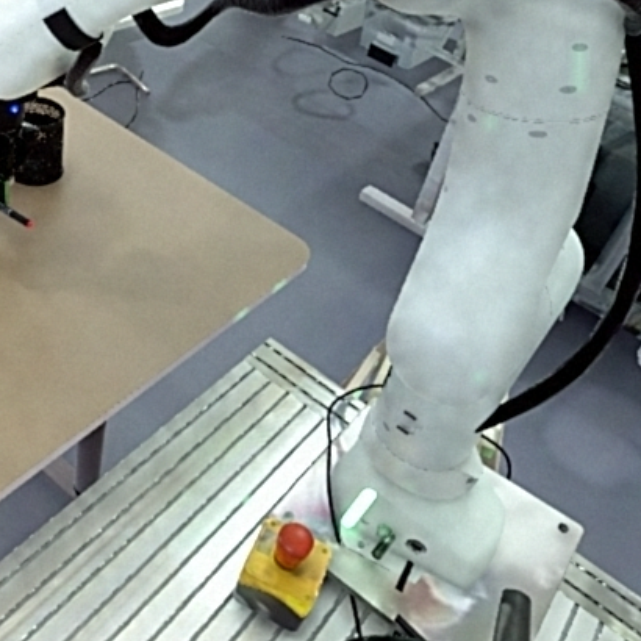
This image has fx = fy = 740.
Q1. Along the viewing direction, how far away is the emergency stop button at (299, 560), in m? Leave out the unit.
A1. 0.76

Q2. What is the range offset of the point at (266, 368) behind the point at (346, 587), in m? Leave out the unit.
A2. 0.22

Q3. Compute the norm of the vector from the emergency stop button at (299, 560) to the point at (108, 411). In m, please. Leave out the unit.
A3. 0.25

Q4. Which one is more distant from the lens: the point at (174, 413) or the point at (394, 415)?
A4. point at (174, 413)

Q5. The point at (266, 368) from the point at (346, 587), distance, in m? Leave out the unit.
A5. 0.33

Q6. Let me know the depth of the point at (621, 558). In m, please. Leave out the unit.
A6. 1.96

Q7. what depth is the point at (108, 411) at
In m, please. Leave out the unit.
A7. 0.78

